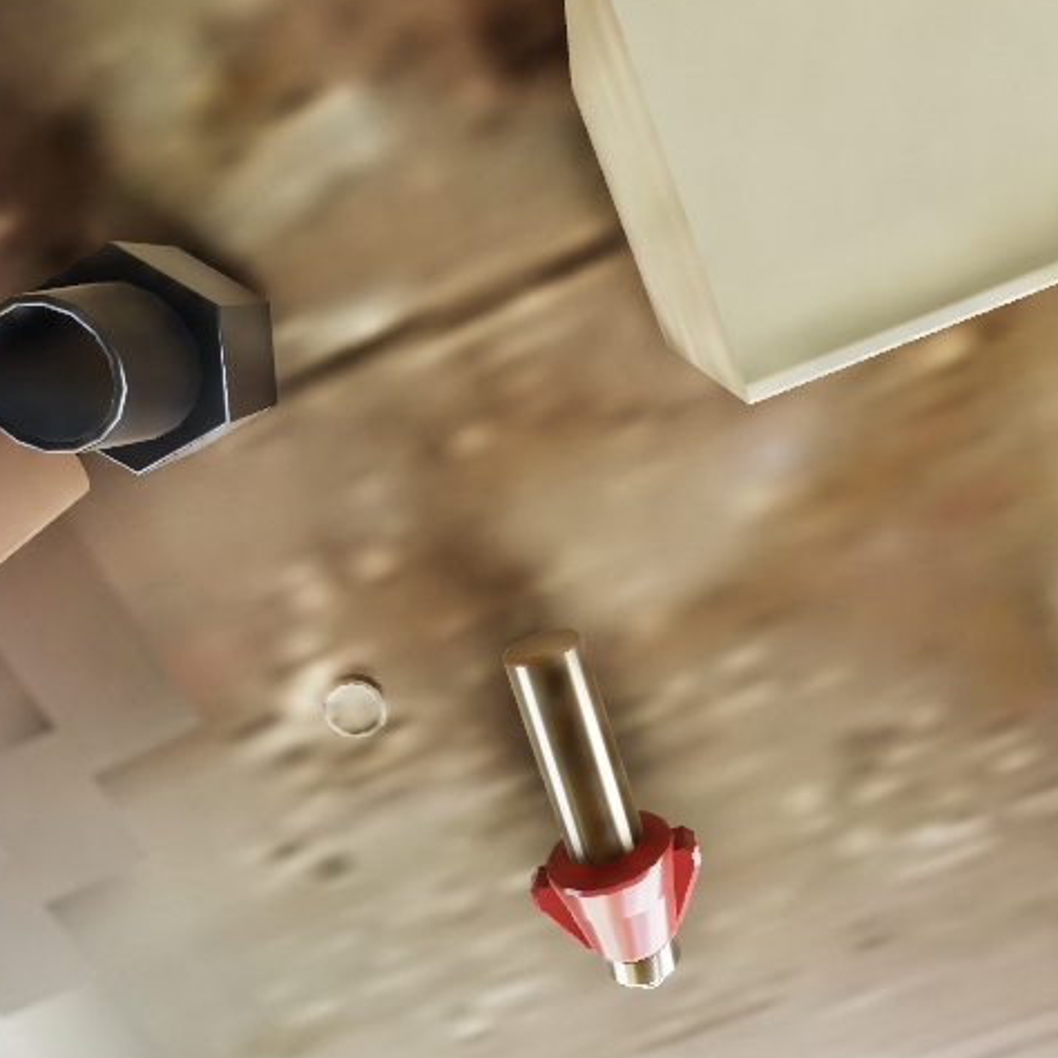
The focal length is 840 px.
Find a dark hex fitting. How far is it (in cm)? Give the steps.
Position in the image: (172, 371)
Edges: (0, 430), (249, 292)
Size in the image = sqrt((249 - 0)^2 + (430 - 292)^2) = 285 px
Physical size: about 3.2 cm
Depth = focal length * physical size / size in the image = 840 * 3.2 / 285 = 9.4 cm
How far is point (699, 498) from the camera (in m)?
0.112
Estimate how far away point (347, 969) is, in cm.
13.6
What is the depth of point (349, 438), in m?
0.110
